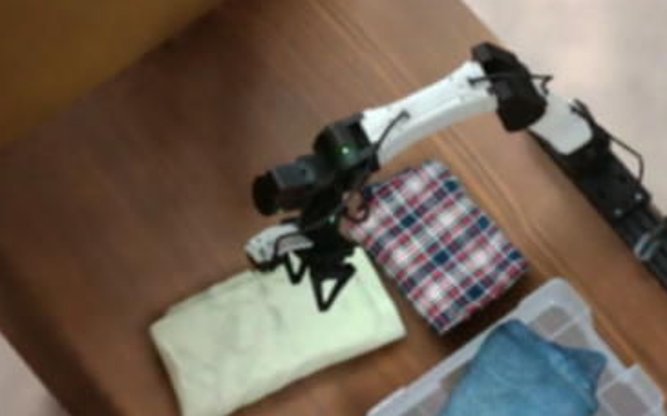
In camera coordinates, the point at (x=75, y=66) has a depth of 4.44 metres.
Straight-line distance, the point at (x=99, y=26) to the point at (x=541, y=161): 0.68 metres.
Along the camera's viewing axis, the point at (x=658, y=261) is 4.38 metres out.
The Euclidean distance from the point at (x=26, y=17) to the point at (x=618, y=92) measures 1.44 metres.
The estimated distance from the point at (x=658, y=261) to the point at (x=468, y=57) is 0.44 metres.
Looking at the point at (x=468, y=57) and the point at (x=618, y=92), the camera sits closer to the point at (x=468, y=57).
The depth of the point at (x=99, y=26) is 4.39 metres.
